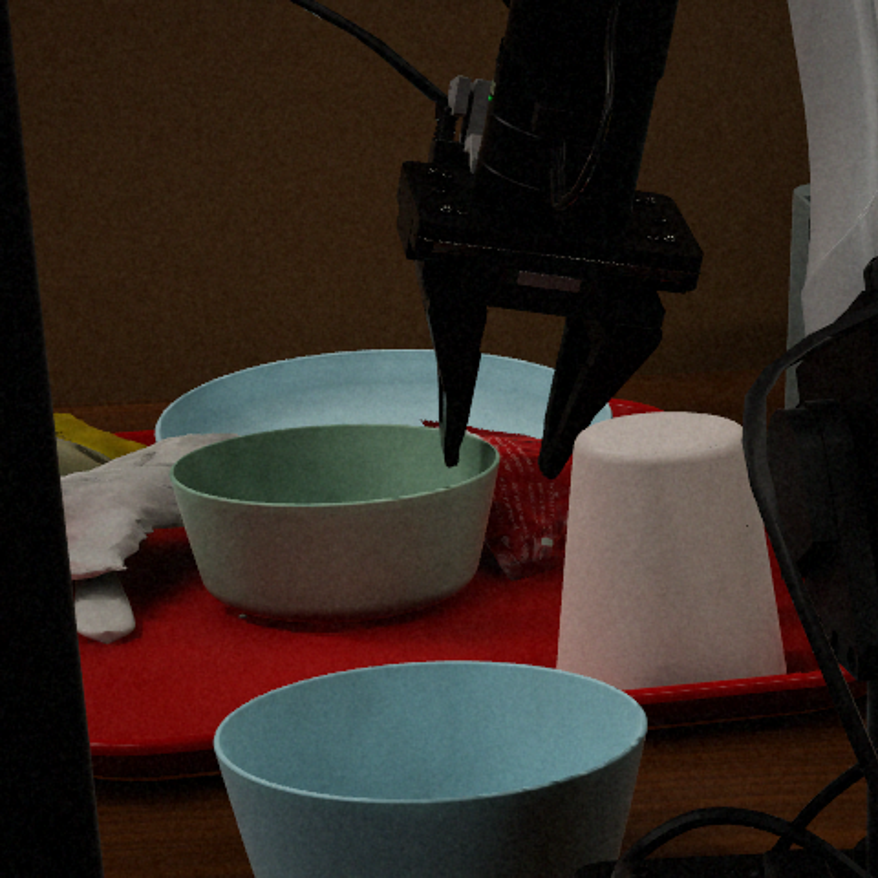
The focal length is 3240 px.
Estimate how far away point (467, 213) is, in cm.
112.2
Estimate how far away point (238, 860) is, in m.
0.932
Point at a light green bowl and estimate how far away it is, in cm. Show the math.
Position in the image: (315, 505)
Edge pixels: (185, 524), (486, 524)
Span in pixels = 486 - 185 = 301 px
Physical span ≈ 10.6 cm
Depth = focal length * physical span / span in pixels = 3240 * 10.6 / 301 = 114.1 cm
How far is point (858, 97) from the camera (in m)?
0.772
